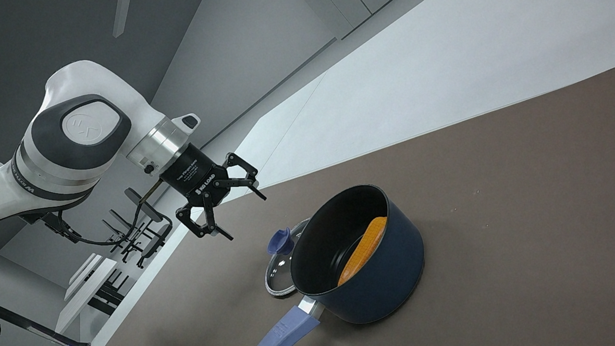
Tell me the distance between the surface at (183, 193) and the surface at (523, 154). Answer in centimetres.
Straight line: 48.3 centimetres.
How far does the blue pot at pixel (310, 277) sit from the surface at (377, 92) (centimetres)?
~60.3 centimetres
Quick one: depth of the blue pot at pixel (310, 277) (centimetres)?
It's 46.0 centimetres away.
